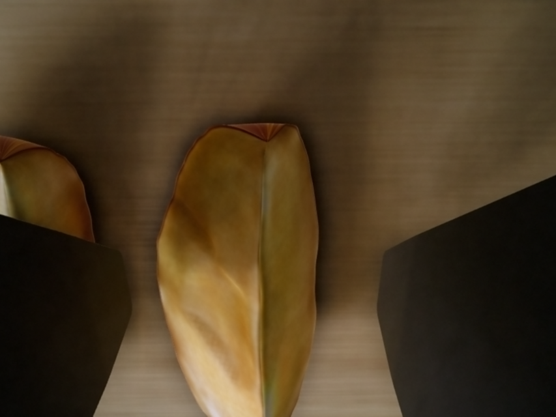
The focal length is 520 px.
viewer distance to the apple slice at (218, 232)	0.072 meters
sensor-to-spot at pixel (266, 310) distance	0.073 meters
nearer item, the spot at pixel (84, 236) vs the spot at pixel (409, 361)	the spot at pixel (409, 361)
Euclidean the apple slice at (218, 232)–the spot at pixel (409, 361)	0.030 meters
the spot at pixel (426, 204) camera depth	0.086 meters
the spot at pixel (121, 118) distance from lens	0.078 meters
